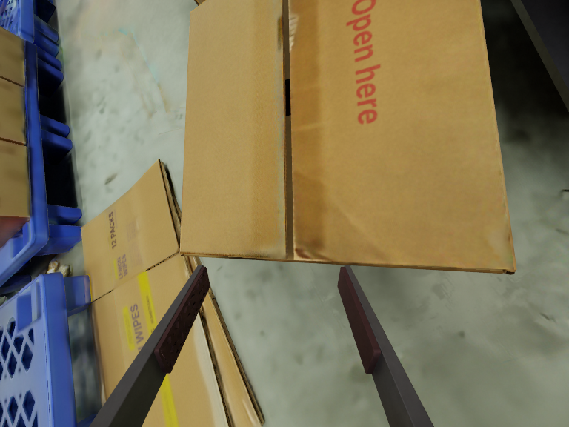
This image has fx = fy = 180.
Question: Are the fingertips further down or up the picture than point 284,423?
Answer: Up.

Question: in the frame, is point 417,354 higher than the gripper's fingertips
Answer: No.

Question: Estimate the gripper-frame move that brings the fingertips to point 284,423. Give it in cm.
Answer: Right: 0.7 centimetres / down: 44.5 centimetres / forward: 4.9 centimetres.

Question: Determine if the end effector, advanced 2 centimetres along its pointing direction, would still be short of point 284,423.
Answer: Yes.

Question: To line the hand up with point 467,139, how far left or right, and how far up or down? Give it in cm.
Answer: Right: 13.5 centimetres / up: 8.9 centimetres.

